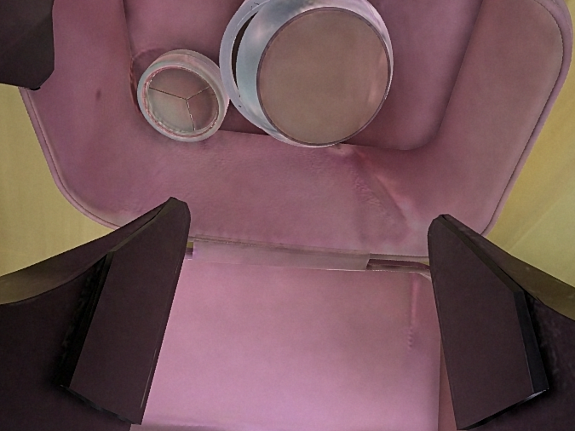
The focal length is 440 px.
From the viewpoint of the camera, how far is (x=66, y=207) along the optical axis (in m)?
0.332

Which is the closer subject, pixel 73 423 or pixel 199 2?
pixel 73 423

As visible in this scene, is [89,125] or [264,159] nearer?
[89,125]

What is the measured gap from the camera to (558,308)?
0.079 meters

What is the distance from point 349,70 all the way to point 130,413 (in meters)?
0.153

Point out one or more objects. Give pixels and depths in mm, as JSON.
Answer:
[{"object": "small round jar", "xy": [191, 85], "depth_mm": 235}]

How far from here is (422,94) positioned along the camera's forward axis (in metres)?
0.246

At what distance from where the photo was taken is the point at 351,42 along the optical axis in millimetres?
184

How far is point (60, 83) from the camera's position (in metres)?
0.181

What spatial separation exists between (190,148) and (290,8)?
0.106 meters

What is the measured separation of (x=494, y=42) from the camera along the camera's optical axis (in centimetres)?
19.4

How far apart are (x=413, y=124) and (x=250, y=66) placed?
0.379 ft

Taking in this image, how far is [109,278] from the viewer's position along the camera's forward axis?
94 millimetres

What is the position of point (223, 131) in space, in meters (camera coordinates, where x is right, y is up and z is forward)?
(-0.039, 0.052, 0.272)

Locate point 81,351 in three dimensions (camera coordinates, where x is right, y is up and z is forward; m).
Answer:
(-0.039, -0.026, 0.085)

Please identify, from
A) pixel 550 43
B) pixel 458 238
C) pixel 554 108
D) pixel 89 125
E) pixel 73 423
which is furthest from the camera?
pixel 554 108

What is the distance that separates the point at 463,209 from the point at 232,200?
113 millimetres

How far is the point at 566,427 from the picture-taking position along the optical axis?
7.5 centimetres
